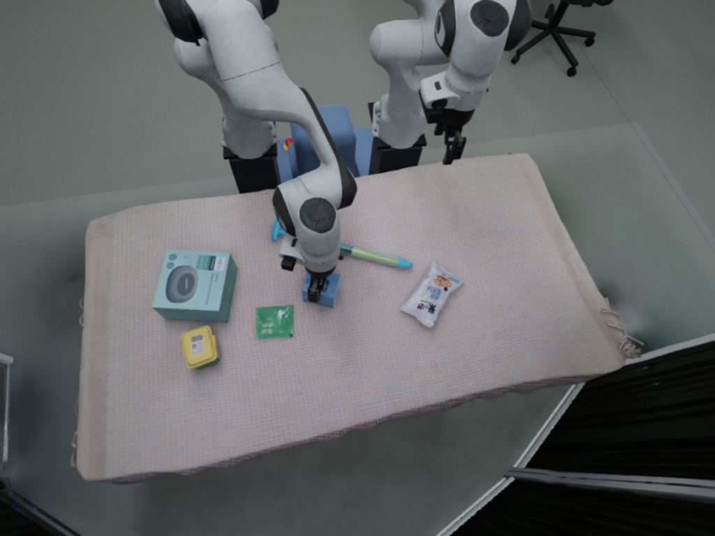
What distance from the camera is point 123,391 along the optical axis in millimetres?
1003

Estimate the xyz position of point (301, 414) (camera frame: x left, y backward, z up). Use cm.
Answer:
(13.5, -100.3, -35.8)

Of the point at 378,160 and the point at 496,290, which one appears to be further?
the point at 378,160

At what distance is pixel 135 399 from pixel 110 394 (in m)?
0.063

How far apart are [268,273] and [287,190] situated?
15.50 inches

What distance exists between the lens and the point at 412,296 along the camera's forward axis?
1134 mm

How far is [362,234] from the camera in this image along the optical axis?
123.3 cm

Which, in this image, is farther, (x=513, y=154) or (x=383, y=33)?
(x=513, y=154)

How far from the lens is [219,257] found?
1.067 metres

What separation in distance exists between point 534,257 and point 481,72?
25.66 inches

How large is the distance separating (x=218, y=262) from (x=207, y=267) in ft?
0.101

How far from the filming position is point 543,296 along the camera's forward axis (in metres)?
1.179

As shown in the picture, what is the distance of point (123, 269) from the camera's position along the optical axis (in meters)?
1.141

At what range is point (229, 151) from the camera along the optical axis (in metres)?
1.326

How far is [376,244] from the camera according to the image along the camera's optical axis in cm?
122.0

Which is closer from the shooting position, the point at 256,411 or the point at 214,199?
the point at 256,411

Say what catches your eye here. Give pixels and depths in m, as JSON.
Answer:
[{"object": "large teal box", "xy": [199, 273], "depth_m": 1.045}, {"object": "green flat packet", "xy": [272, 319], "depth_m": 1.096}, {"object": "green toy tube", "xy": [359, 252], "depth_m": 1.175}, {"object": "green tub", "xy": [197, 352], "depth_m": 0.982}, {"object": "white snack bag", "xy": [440, 287], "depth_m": 1.136}]

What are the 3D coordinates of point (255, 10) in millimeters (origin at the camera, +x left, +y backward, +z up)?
(170, -688, 431)
